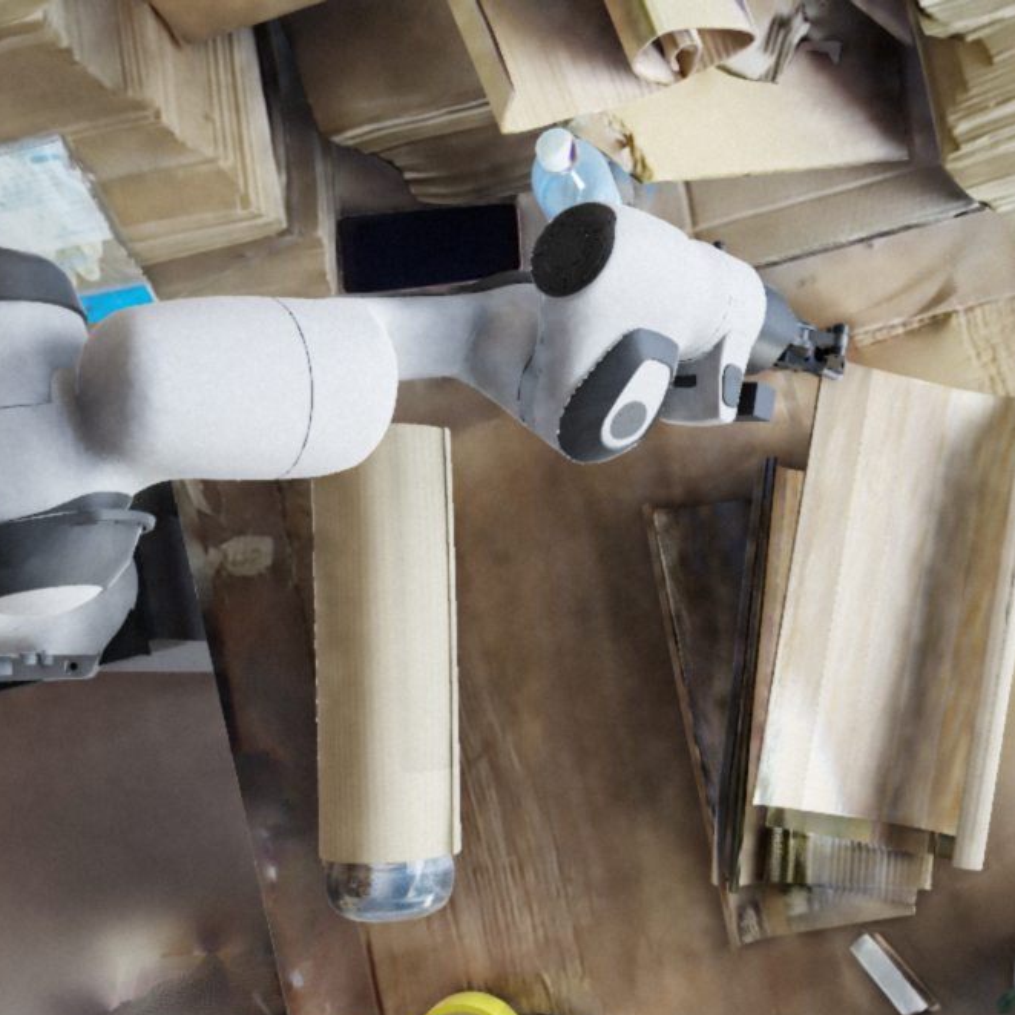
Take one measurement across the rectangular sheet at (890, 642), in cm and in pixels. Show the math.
True size ≈ 39.1 cm
Edge pixels: (861, 818), (934, 383)
Apparent size = √((934 - 861)² + (818 - 383)²) = 441 px
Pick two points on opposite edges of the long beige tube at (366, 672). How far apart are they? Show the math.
True size ≈ 12.9 cm
Edge pixels: (315, 673), (456, 671)
Apparent size = √((456 - 315)² + (673 - 671)²) = 141 px
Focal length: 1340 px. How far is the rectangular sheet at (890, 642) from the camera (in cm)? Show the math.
Depth = focal length × true size / apparent size = 1340 × 39.1 / 441 = 118.8 cm
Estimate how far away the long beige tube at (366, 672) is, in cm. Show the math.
Depth = focal length × true size / apparent size = 1340 × 12.9 / 141 = 122.6 cm
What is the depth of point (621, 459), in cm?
128.9
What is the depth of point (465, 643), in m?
1.30
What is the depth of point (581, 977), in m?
1.26
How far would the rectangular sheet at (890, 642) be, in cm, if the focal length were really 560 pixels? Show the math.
Depth = focal length × true size / apparent size = 560 × 39.1 / 441 = 49.7 cm
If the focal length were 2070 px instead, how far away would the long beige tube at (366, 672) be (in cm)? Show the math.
Depth = focal length × true size / apparent size = 2070 × 12.9 / 141 = 189.4 cm
